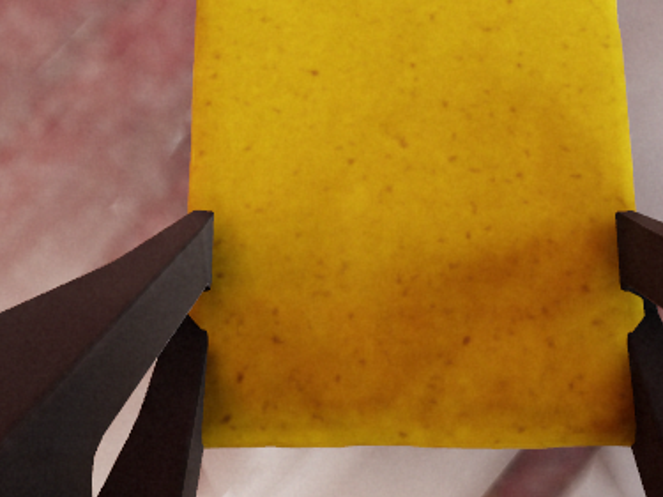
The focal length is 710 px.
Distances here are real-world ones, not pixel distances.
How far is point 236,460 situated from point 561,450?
77 millimetres

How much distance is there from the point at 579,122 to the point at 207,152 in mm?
59

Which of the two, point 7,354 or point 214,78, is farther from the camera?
point 214,78

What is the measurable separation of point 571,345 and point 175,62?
12.6cm

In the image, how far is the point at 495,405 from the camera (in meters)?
0.11

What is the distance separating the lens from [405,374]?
0.11 meters

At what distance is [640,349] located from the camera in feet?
0.35

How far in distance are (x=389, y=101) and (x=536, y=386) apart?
49mm

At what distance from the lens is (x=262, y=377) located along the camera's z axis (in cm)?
10.7

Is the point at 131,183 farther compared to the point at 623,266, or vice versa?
the point at 131,183

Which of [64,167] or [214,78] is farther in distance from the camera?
[64,167]

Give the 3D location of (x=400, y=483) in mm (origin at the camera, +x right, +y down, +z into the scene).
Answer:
(16, 56, 174)

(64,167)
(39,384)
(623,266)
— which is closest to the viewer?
(39,384)

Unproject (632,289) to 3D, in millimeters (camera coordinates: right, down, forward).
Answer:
(46, 6, 109)

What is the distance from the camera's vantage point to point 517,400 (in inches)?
4.21

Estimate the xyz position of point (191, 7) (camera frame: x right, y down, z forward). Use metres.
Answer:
(-0.038, -0.065, 0.186)

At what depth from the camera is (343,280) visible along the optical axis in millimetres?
109

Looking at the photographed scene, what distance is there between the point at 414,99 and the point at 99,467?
0.12 meters

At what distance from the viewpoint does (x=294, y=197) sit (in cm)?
11.0

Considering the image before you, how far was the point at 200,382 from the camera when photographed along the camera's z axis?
10.4cm

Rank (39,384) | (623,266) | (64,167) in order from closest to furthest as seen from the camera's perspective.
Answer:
(39,384) → (623,266) → (64,167)

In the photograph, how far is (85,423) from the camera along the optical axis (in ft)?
0.20

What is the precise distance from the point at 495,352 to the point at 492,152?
0.03m
